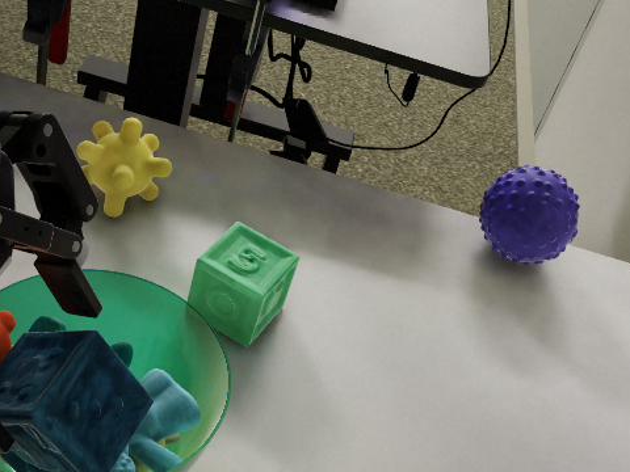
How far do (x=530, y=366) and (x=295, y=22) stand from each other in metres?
0.353

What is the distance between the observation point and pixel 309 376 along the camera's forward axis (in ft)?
2.118

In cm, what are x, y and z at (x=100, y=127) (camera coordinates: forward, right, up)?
(71.4, -16.6, 8.4)

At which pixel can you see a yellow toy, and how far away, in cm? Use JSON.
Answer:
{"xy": [117, 178], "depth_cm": 67.7}

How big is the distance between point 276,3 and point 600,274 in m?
0.380

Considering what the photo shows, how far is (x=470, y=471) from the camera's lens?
620 mm

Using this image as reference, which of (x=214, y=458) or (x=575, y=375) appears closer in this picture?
(x=214, y=458)

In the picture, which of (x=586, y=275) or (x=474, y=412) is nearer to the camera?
(x=474, y=412)

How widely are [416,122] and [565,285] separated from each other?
1.360 meters

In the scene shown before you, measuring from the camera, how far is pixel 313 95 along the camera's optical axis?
2.091 meters

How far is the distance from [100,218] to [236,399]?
7.54 inches

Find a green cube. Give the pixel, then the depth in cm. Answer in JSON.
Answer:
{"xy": [239, 308], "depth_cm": 63.4}

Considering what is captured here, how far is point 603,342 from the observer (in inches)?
29.55

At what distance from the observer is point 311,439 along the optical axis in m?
0.606

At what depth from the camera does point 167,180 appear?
2.501 ft

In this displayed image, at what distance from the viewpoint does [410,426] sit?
0.635 m

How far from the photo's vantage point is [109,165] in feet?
2.264

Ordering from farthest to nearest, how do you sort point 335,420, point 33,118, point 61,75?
point 61,75
point 335,420
point 33,118

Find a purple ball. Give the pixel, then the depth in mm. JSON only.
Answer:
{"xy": [523, 230], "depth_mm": 747}

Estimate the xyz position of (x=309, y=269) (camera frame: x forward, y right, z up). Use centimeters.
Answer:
(72.6, -0.5, -2.7)
